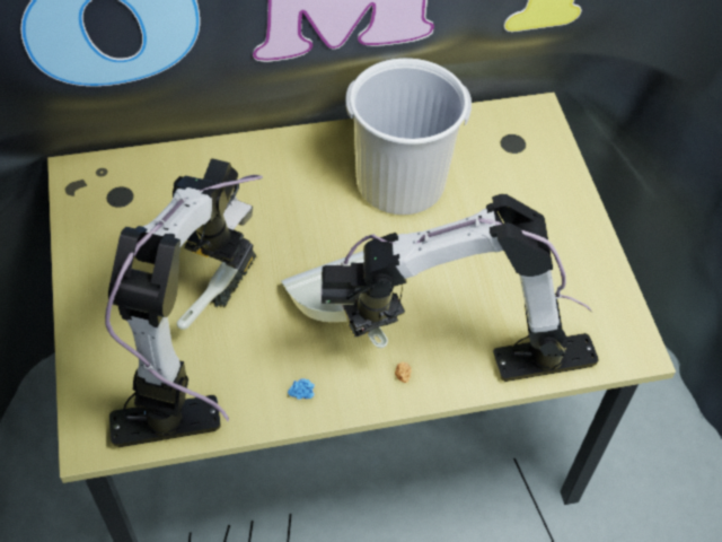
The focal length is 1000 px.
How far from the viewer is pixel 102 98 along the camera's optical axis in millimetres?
1962

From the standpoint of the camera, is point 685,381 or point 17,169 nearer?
point 17,169

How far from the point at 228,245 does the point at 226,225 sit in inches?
1.91

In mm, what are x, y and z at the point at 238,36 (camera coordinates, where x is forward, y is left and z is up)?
(1907, 232, 444)

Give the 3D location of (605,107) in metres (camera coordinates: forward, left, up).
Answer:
(2.446, -0.595, 0.397)

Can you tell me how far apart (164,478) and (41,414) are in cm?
39.2

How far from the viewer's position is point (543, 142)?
232.8 centimetres

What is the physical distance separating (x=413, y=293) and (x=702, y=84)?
2.667 ft

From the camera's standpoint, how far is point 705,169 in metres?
2.34

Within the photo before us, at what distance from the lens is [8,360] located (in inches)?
103.06

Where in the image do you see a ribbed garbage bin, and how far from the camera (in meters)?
(433, 102), 2.157 meters

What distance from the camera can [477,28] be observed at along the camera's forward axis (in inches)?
81.47

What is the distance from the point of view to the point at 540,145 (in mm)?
2324

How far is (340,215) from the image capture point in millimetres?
2184

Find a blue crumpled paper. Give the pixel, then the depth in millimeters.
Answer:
(299,391), 1899 millimeters

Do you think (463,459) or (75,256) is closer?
(75,256)

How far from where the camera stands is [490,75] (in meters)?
2.40

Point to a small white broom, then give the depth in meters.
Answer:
[223,285], 1.998 meters

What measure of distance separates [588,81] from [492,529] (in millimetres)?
1136

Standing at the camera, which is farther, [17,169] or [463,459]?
[463,459]
